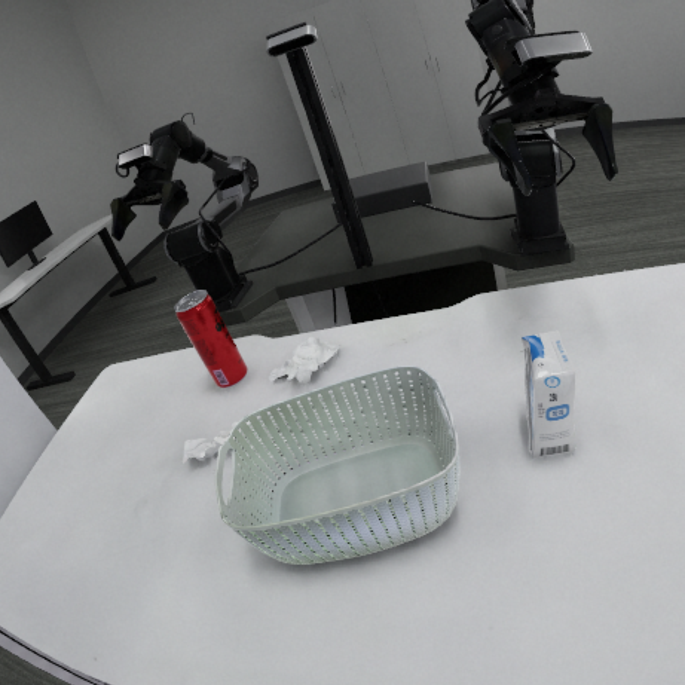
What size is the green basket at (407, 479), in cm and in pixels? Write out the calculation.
True span ≈ 21.7 cm
Opposite edges: (218, 508), (457, 436)
Apparent span = √((457 - 218)² + (508 - 436)²) = 250 px
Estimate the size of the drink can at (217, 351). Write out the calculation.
True span ≈ 15.5 cm
Opposite edges: (187, 294), (235, 386)
Apparent span = √((235 - 187)² + (386 - 294)²) = 104 px
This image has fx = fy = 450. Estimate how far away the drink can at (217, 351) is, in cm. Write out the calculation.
Distance from the camera = focal length · true span / apparent span = 450 · 15.5 / 104 = 67.1 cm
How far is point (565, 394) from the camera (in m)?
0.36
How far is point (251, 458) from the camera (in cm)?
45.4
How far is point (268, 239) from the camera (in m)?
1.16
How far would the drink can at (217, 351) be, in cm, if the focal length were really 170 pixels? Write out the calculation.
Distance from the camera = focal length · true span / apparent span = 170 · 15.5 / 104 = 25.3 cm
